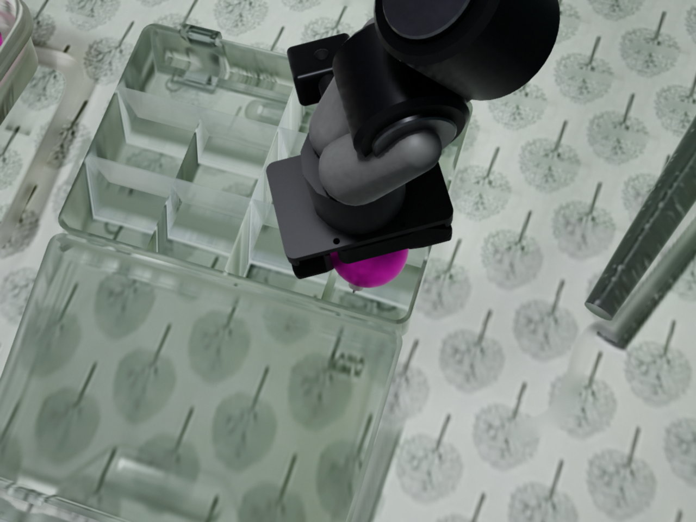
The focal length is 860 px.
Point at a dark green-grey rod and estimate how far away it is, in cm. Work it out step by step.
Location: (669, 188)
Edges: (638, 210), (674, 231)
Size in pixels = √((674 - 638)² + (231 - 210)²) = 42 px
Actual size ≈ 3.1 cm
Depth = focal length × actual size / size in pixels = 860 × 3.1 / 42 = 63.5 cm
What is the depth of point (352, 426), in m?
0.64
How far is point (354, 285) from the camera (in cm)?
59.7
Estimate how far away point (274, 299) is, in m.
0.65
